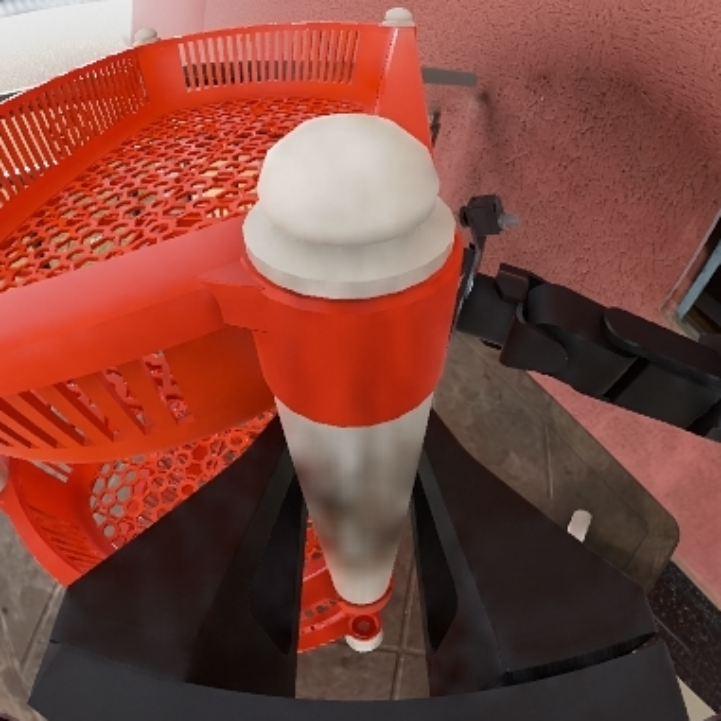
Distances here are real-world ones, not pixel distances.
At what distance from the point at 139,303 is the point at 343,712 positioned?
1.76 inches

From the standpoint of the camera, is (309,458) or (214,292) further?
(309,458)

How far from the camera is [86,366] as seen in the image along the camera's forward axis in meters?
0.040

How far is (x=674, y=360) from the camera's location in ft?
1.019

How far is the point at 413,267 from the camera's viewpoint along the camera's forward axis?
0.127 feet

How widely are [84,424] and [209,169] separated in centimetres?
16.9

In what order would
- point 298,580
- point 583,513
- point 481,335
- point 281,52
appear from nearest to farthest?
point 298,580 → point 281,52 → point 481,335 → point 583,513

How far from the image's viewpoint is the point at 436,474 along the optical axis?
0.070m

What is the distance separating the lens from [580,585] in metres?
0.043

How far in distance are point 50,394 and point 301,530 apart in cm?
6.2

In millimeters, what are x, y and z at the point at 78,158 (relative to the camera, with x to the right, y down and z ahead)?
(-172, -113, 204)

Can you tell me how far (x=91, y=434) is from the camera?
7.4 cm

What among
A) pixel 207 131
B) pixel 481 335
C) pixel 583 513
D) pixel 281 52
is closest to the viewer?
pixel 207 131

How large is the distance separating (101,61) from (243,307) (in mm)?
298

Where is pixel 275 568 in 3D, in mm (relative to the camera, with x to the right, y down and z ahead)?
(-19, 47, 90)

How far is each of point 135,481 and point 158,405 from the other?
21.8cm

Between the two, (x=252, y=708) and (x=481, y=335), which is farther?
(x=481, y=335)

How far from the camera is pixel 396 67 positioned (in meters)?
0.115

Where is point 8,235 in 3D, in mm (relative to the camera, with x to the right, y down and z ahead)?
(-171, -51, 157)

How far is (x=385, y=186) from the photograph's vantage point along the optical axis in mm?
35

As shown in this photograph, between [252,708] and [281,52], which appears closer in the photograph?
[252,708]

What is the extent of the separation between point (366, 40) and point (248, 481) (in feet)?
0.976

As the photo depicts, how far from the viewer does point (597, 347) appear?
32.2 centimetres
